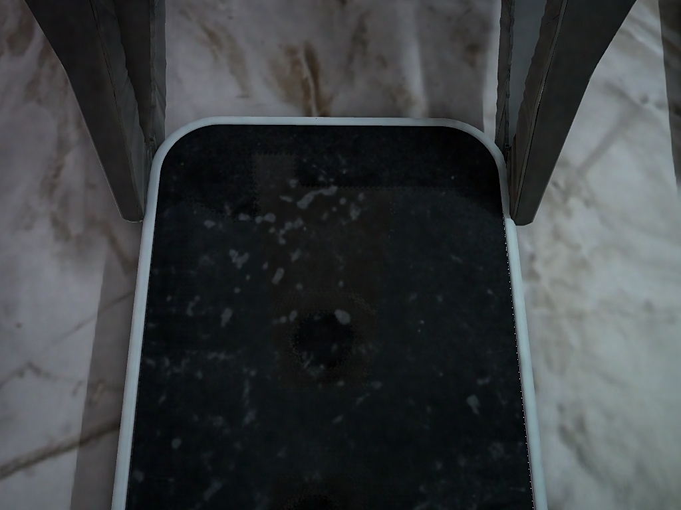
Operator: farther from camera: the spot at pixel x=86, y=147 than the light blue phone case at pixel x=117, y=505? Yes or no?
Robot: yes
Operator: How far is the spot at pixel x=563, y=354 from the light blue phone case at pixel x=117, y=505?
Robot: That's roughly 0.093 meters.
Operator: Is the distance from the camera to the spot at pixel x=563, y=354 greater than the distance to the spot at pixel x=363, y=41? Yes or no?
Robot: no
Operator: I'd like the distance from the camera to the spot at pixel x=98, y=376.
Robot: Approximately 0.144 meters.
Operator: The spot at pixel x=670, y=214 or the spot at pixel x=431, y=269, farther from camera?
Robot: Looks like the spot at pixel x=670, y=214.
